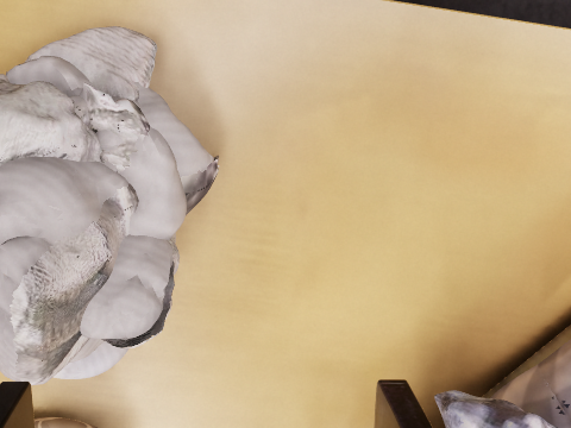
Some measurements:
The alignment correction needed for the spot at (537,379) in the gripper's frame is 19.1 centimeters right and 10.3 centimeters down.
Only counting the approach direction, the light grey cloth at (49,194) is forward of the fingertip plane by 13.2 centimeters.
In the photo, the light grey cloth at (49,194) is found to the left of the gripper.
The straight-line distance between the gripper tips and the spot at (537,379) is 30.3 centimeters.
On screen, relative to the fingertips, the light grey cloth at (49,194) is higher.
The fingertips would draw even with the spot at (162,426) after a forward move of 25.4 centimeters.
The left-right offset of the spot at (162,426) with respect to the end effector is 3.9 centimeters left.
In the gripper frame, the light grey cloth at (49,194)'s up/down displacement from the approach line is 2.7 centimeters up.
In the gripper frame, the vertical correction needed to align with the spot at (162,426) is 15.9 centimeters down.
